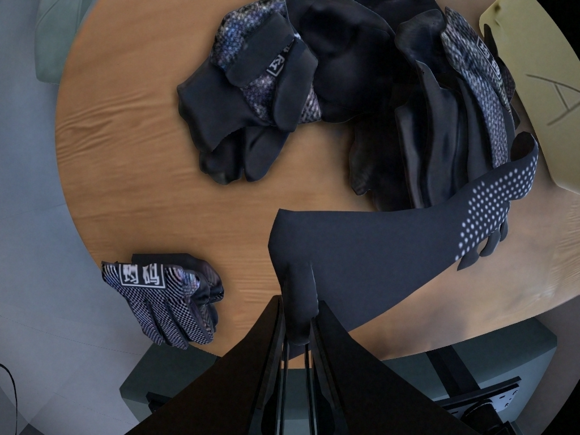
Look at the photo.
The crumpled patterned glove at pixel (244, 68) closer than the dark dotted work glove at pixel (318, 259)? nope
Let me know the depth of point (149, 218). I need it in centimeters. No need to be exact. 25
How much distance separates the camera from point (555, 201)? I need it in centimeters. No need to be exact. 22
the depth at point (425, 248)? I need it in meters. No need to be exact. 0.09
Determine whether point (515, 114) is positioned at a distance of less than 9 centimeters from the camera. nope
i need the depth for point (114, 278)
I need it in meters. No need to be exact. 0.21
